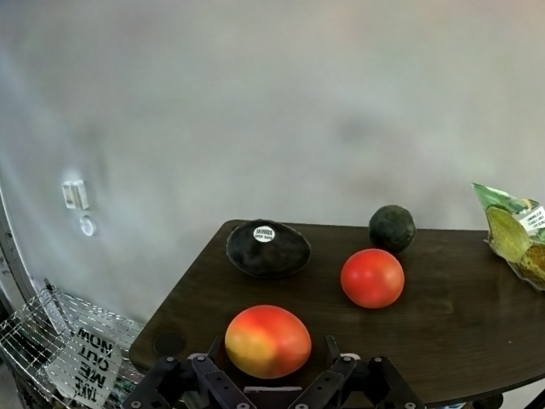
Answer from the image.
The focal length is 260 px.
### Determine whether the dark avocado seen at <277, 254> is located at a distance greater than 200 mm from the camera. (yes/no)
Yes.

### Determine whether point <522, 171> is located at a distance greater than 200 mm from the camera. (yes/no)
Yes.

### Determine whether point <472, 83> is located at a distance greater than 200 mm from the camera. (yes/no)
Yes.

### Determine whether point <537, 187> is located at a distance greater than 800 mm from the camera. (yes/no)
No.

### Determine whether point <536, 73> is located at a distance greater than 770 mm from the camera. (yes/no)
No.

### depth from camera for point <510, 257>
Roughly 250 mm.

